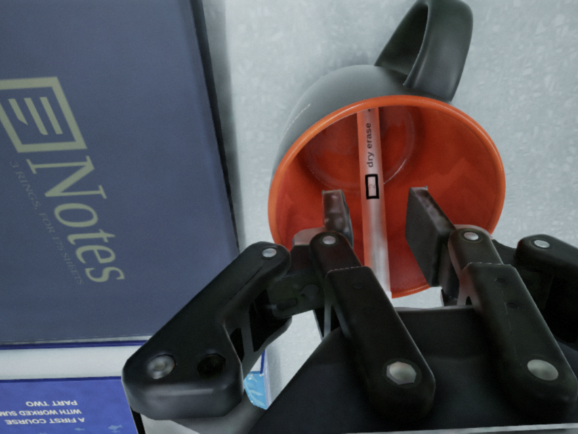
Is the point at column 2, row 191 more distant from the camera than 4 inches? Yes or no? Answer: Yes
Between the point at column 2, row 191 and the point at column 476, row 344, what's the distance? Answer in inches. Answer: 9.4 inches
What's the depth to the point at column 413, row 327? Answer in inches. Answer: 3.7 inches
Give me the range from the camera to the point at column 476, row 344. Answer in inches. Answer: 3.5 inches
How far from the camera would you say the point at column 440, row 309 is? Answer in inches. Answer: 3.9 inches
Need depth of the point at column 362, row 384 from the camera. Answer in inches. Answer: 3.2 inches
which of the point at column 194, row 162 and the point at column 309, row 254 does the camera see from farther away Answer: The point at column 194, row 162
